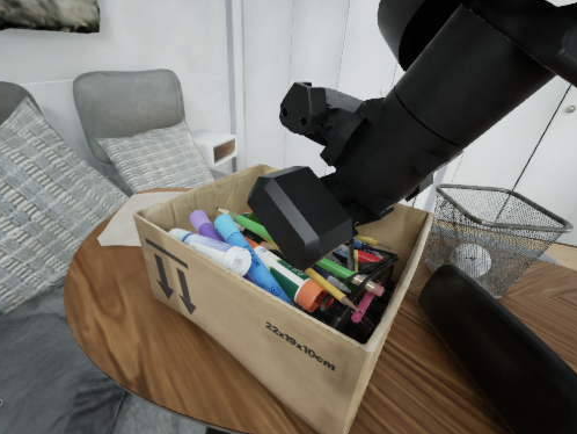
**Is the wire mesh basket located at (542, 210) or is the yellow pencil located at (323, 284) the farther one from the camera?**
wire mesh basket

**Work out which of the spot at (283, 258) and the spot at (287, 291) is closer to the camera.**
spot at (287, 291)

**From where this photo was taken, how far away is the spot at (396, 33), in centimetres?**
18.5

**Which one is more in the foreground, the long black case located at (520, 392) or the spot at (107, 85)?**
long black case located at (520, 392)

**Does the spot at (112, 333) lie farther from the camera than the spot at (170, 425)? True or false?**
false

**Give me the depth of the spot at (388, 318). Measure in centimetres.**
17.1

